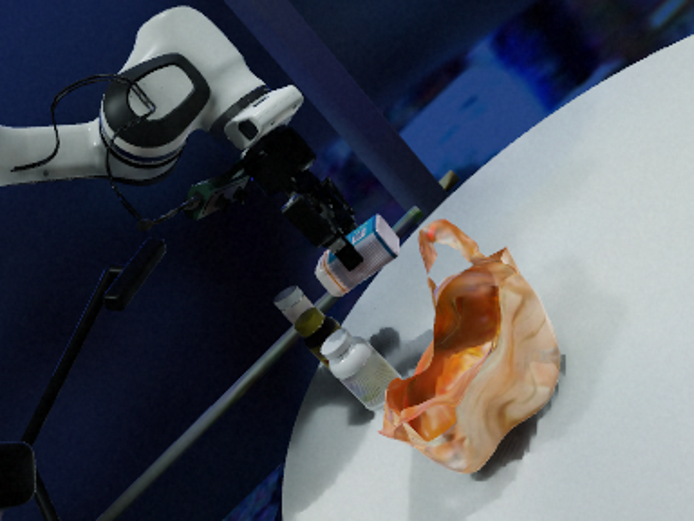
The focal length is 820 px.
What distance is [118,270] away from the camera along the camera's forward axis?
1320mm

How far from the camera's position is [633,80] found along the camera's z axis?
45.89 inches

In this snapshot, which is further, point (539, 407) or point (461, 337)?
point (461, 337)

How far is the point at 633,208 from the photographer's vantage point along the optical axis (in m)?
0.91

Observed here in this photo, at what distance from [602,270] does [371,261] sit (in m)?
0.25

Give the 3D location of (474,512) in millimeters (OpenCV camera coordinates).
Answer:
(114, 225, 726)

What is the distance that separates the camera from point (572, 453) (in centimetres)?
69.6

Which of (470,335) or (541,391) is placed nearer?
(541,391)

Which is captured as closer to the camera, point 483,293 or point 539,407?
point 539,407

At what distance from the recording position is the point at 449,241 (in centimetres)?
86.4

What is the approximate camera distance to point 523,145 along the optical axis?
4.154ft

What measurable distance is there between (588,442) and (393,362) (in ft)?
1.23

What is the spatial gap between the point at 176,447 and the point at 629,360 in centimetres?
128.4

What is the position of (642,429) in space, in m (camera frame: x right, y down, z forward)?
(0.242, 0.138, 0.660)

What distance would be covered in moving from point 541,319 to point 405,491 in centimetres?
22.1

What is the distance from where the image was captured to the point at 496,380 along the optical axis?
2.406ft

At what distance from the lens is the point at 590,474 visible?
66.3cm
